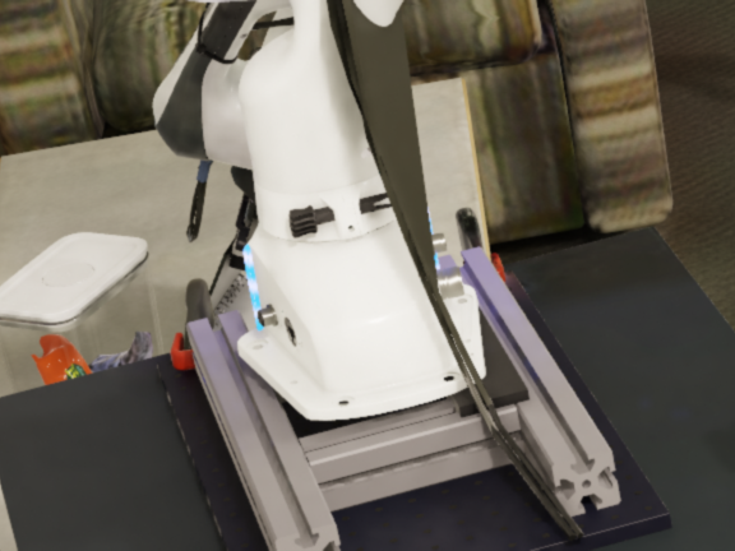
[request] Camera-to-white container lid at [66, 286] range, in meters? Reply in plain English.
[reply] The white container lid at [66, 286] appears at a camera distance of 3.35 meters.
[request] Camera-to-spot at pixel [546, 347] range, in meters? Reply in plain English.
[reply] The spot at pixel [546, 347] appears at a camera distance of 2.74 meters.
[request] Camera-to-spot at pixel [118, 246] range, in meters? Reply in plain English.
[reply] The spot at pixel [118, 246] appears at a camera distance of 3.41 meters.
[request] Camera-to-spot at pixel [682, 42] range, in meters? Reply in plain English.
[reply] The spot at pixel [682, 42] appears at a camera distance of 5.17 meters.
